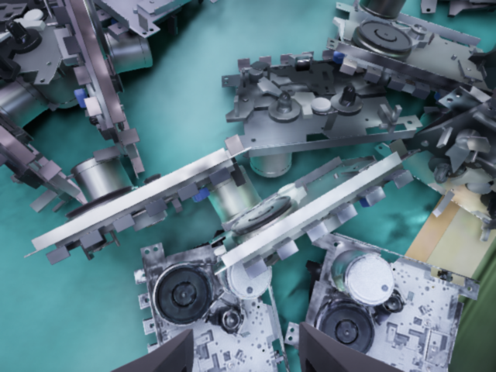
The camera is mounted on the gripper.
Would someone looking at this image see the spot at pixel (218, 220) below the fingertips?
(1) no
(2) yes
1
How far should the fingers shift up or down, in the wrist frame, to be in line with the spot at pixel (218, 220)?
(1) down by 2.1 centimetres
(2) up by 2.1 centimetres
2
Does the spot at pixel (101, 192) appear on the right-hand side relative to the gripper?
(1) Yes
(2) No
2
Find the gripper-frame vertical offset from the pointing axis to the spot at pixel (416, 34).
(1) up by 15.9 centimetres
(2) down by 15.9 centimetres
1
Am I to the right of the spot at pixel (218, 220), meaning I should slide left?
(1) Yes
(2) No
1
